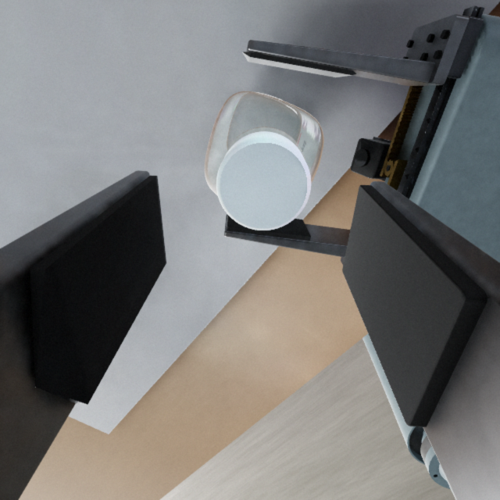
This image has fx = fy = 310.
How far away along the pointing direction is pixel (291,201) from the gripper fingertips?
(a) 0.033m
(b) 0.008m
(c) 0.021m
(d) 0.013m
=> a
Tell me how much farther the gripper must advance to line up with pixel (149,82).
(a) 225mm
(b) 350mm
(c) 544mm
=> a
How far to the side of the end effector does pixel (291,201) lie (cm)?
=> right 1.3cm
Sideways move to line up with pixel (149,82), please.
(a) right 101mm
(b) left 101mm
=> b
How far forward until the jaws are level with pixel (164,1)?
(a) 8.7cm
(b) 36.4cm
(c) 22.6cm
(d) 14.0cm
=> c
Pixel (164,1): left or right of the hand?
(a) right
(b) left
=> b
